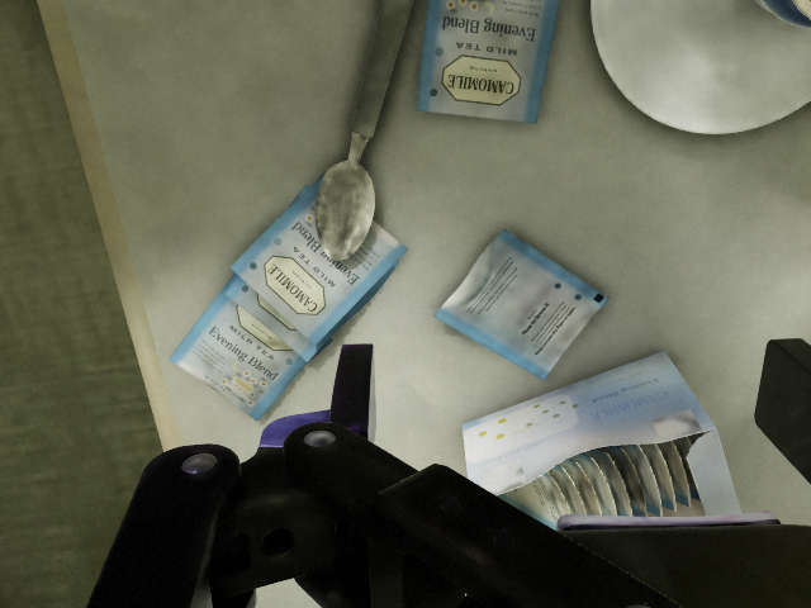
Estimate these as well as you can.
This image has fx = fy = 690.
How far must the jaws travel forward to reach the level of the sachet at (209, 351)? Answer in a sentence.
Measured along the approach axis, the fingertips are short of the sachet at (209, 351) by 8.9 in.

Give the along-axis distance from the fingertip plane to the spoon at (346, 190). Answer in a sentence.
Along the gripper's pointing direction, the spoon at (346, 190) lies ahead of the fingertips by 8.8 in.

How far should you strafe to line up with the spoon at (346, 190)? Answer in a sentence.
The left/right gap between the gripper fingers and the spoon at (346, 190) measures 2.6 in to the left.

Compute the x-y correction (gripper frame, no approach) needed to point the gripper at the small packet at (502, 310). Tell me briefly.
It's 0.9 in to the right and 2.9 in down.

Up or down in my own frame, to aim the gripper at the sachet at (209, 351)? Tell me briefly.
Go down.

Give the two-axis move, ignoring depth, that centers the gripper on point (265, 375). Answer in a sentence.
The planar move that aligns the end effector with point (265, 375) is 4.7 in to the left and 4.6 in down.

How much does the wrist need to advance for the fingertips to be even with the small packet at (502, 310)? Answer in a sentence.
The axial distance from the jaws to the small packet at (502, 310) is 8.8 in.

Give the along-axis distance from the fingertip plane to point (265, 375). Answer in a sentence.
Projected onto the approach axis, the distance from the fingertips to point (265, 375) comes to 8.9 in.

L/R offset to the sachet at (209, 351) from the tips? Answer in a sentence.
The arm's lateral step to align the jaws with the sachet at (209, 351) is 5.9 in to the left.

